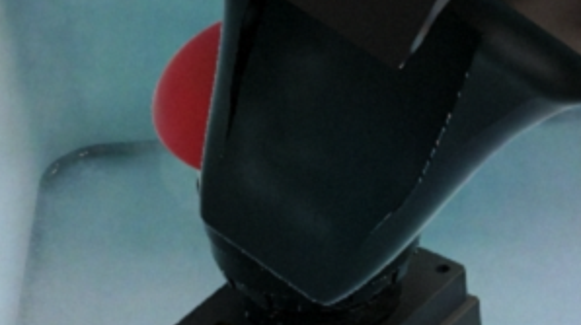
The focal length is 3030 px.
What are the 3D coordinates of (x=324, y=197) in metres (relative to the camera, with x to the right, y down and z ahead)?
(0.004, 0.004, 0.349)

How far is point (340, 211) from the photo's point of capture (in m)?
0.349

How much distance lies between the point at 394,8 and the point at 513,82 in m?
0.035

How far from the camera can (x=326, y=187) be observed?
0.348 m

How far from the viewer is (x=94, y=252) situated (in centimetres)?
48.9

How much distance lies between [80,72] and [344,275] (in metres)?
0.158

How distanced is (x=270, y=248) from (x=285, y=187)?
1.0 centimetres

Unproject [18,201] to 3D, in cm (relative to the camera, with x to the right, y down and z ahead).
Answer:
(-4.4, 0.6, 48.5)

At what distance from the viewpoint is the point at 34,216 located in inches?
19.55

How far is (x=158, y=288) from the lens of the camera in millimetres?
479

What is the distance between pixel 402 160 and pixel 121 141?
0.176m

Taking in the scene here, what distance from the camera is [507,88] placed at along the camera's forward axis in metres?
0.309

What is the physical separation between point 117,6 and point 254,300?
114 mm

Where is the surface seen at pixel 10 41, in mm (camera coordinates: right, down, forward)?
(-45, -20, 492)

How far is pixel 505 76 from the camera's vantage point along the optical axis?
1.008 feet

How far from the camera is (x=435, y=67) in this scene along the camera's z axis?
0.332 metres

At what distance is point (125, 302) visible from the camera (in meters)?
0.477
